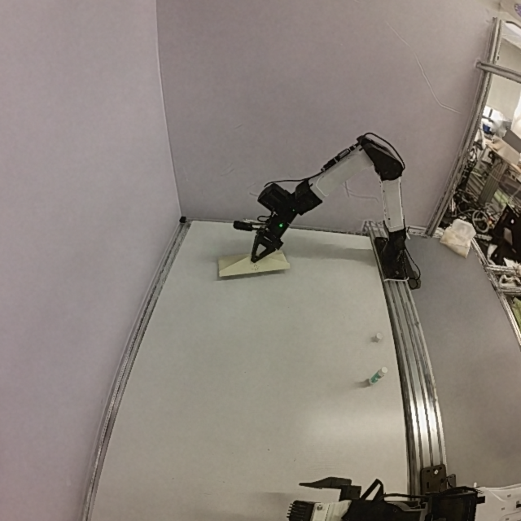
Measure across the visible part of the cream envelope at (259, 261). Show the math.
Physical size ≈ 21.7 cm
Endpoints: (219, 266), (285, 259)
Size in the image = √((285 - 219)² + (266 - 259)²) = 66 px
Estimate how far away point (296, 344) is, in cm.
68.1
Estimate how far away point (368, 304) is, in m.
0.773
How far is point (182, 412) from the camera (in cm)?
54.2
